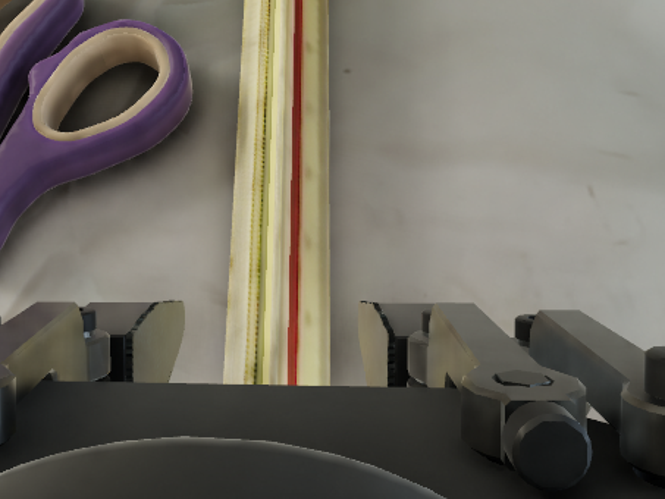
Which horizontal and vertical shift centers the end effector on the yellow triangular ruler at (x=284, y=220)?
a) right 3 mm, then down 21 mm b) right 3 mm, then up 21 mm
Answer:
b)
Suppose you drive the end effector forward by 78 mm. Would you still come up short of the surface at (x=228, y=168)?
a) Yes b) No
Answer:
b)
For the surface at (x=250, y=53), what's the left/right correction for the gripper (millimeters)?
Answer:
Left 8 mm
With 24 mm more along my pointing direction, would I still be short of the surface at (x=250, y=53)?
a) Yes b) No
Answer:
a)
What lateral and vertical jog brings the TCP onto the line toward the surface at (x=228, y=168)?
a) left 13 mm, then up 32 mm b) left 13 mm, then down 32 mm
Answer:
a)
What is the depth gap between the gripper fingertips and the yellow triangular ruler, along the approach direction only (millimeters)?
Answer:
12 mm
